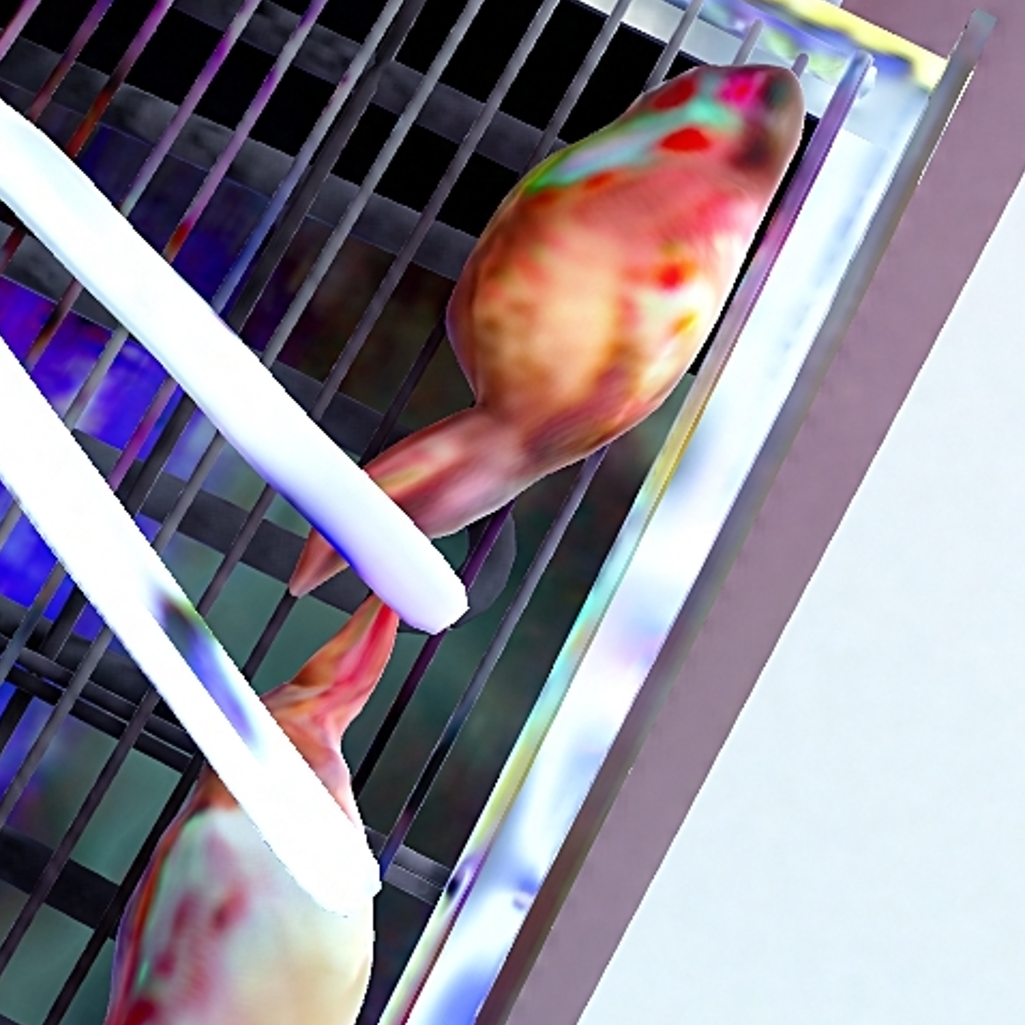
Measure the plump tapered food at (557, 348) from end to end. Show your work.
Physical size ≈ 12.6 cm
Opposite edges: (452, 533), (719, 66)
Size in the image = √((719 − 452)² + (533 − 66)²) = 538 px
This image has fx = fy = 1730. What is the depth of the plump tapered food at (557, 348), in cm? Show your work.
Depth = focal length × physical size ÷ size in the image = 1730 × 12.6 ÷ 538 = 40.5 cm
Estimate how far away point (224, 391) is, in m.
0.290
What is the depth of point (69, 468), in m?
0.330
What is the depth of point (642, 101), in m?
0.410
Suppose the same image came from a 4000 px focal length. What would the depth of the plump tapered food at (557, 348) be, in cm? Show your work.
Depth = focal length × physical size ÷ size in the image = 4000 × 12.6 ÷ 538 = 93.7 cm
